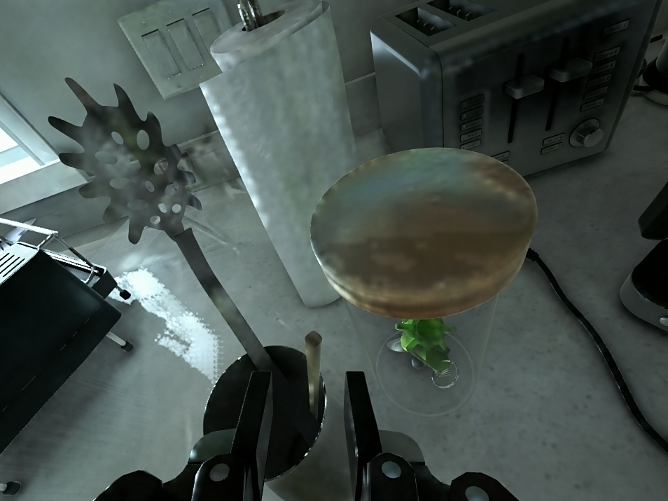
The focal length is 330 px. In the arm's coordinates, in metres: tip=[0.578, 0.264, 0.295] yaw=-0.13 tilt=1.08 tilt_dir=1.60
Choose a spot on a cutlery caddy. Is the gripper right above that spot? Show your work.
Cutlery caddy: pixel (5, 384)
Spot straight below the gripper: (382, 484)
Gap right in the image: about -0.376 m
Gap up in the image: about 0.091 m
Image right, in the arm's axes = (cos(yaw), sin(yaw)) = (cos(-0.13), sin(-0.13)) = (0.992, -0.130)
Image up, in the arm's axes = (-sin(yaw), cos(yaw)) = (0.130, 0.992)
Move = gap right * image right + gap up * image up = -0.376 * (0.992, -0.130) + 0.091 * (0.130, 0.992) = (-0.361, 0.139) m
Target = tip + move = (0.578, 0.264) + (-0.361, 0.139) = (0.217, 0.403) m
Distance to move = sqrt((-0.361)^2 + 0.139^2) = 0.387 m
Lined up (within 0.02 m)? 0.387 >= 0.02, so no
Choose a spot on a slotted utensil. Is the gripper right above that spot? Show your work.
Slotted utensil: pixel (108, 120)
Spot straight below the gripper: (382, 484)
Gap right in the image: about -0.091 m
Gap up in the image: about 0.130 m
Image right, in the arm's axes = (cos(yaw), sin(yaw)) = (cos(-0.13), sin(-0.13)) = (0.992, -0.130)
Image up, in the arm's axes = (-sin(yaw), cos(yaw)) = (0.130, 0.992)
Move = gap right * image right + gap up * image up = -0.091 * (0.992, -0.130) + 0.130 * (0.130, 0.992) = (-0.073, 0.141) m
Target = tip + move = (0.578, 0.264) + (-0.073, 0.141) = (0.505, 0.405) m
Distance to move = sqrt((-0.073)^2 + 0.141^2) = 0.159 m
Lined up (within 0.02 m)? 0.159 >= 0.02, so no
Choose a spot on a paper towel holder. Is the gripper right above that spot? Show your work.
Paper towel holder: pixel (243, 5)
Spot straight below the gripper: (382, 484)
Gap right in the image: about -0.029 m
Gap up in the image: about 0.283 m
Image right, in the arm's axes = (cos(yaw), sin(yaw)) = (cos(-0.13), sin(-0.13)) = (0.992, -0.130)
Image up, in the arm's axes = (-sin(yaw), cos(yaw)) = (0.130, 0.992)
Move = gap right * image right + gap up * image up = -0.029 * (0.992, -0.130) + 0.283 * (0.130, 0.992) = (0.008, 0.285) m
Target = tip + move = (0.578, 0.264) + (0.008, 0.285) = (0.586, 0.549) m
Distance to move = sqrt(0.008^2 + 0.285^2) = 0.285 m
Lined up (within 0.02 m)? 0.285 >= 0.02, so no
